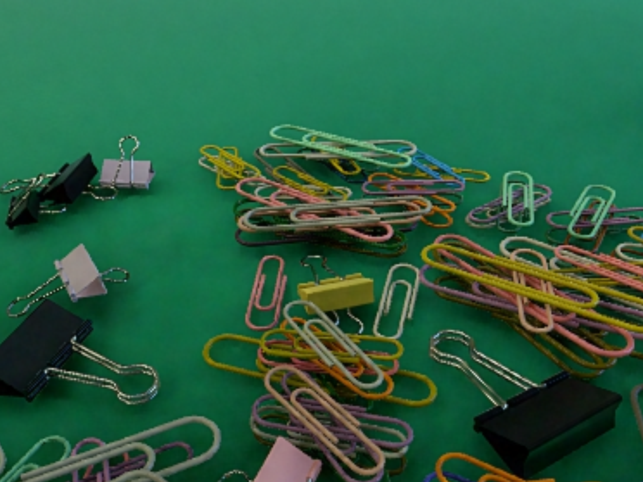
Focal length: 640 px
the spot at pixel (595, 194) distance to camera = 190 millimetres
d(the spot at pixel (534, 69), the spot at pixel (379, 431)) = 202 millimetres
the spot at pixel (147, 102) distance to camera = 248 millimetres
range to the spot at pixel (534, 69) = 271 millimetres
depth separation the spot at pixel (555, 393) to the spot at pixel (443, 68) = 154 millimetres
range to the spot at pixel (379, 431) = 113 millimetres
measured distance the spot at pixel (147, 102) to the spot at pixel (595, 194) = 161 millimetres
